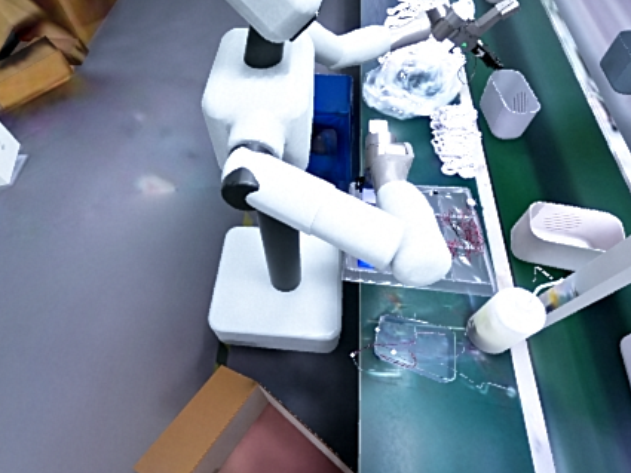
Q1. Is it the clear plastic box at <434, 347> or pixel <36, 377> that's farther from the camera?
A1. Pixel <36, 377>.

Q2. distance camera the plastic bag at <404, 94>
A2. 132 centimeters.

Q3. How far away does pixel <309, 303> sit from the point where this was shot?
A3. 148 centimeters.

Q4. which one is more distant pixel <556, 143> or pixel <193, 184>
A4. Pixel <193, 184>.

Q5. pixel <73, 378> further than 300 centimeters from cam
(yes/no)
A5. No.

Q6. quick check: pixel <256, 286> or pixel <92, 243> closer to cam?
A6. Pixel <256, 286>.

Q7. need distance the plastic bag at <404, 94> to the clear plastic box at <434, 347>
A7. 85 centimeters.

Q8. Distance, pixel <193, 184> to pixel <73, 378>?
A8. 113 centimeters.

